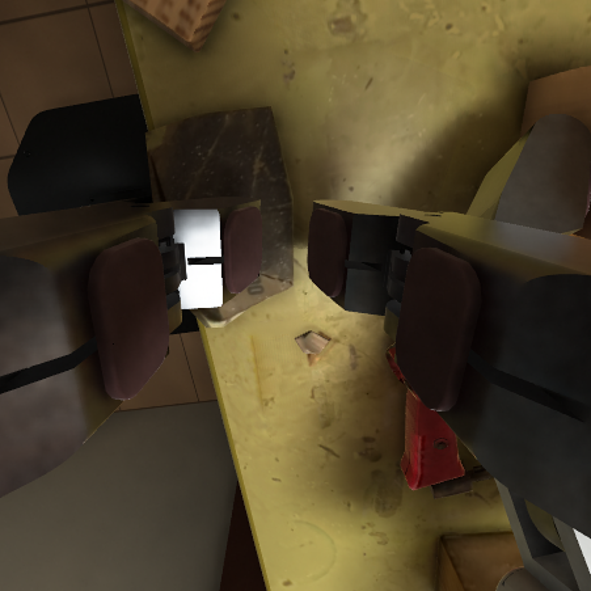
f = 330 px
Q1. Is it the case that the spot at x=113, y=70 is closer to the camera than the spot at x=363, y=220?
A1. no

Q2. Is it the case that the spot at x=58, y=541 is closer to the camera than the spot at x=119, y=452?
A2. yes

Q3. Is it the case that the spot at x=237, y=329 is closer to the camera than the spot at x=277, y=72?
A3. no

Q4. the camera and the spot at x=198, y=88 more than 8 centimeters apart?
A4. yes

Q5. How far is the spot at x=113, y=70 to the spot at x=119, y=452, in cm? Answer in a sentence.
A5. The real-world distance between the spot at x=113, y=70 and the spot at x=119, y=452 is approximately 110.4 centimeters.

